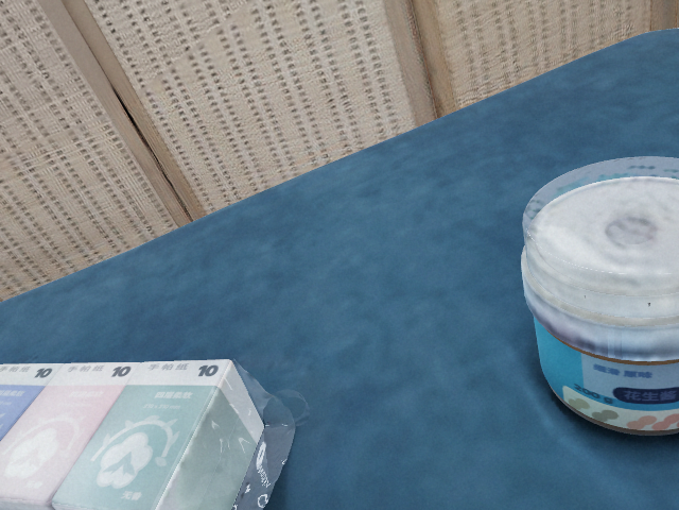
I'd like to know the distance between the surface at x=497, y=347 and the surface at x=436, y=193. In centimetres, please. 15.7
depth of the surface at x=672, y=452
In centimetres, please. 18.6
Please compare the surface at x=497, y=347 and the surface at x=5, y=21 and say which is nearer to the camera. surface at x=497, y=347
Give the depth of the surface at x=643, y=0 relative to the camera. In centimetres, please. 92.2
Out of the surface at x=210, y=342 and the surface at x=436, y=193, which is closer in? surface at x=210, y=342
